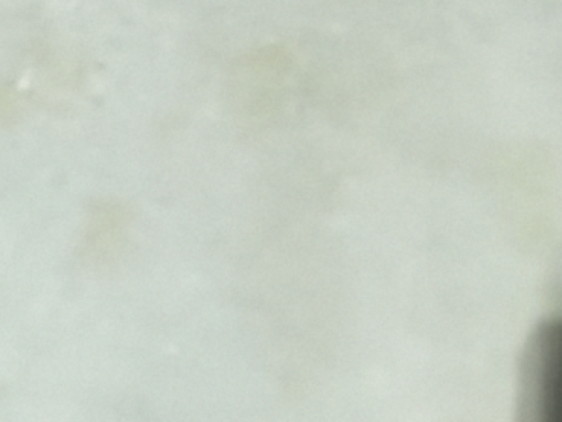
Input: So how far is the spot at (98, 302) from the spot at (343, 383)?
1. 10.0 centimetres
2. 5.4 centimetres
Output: 2
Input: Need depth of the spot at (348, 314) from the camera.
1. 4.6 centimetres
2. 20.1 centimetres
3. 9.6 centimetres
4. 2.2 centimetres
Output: 2
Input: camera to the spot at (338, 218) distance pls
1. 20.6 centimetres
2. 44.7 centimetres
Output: 1
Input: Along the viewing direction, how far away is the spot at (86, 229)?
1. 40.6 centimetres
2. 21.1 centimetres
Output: 2
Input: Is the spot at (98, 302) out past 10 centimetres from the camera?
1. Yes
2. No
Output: 1
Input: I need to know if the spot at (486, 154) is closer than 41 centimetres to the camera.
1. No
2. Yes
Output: 2
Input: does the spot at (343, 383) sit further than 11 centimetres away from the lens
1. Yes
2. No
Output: 1
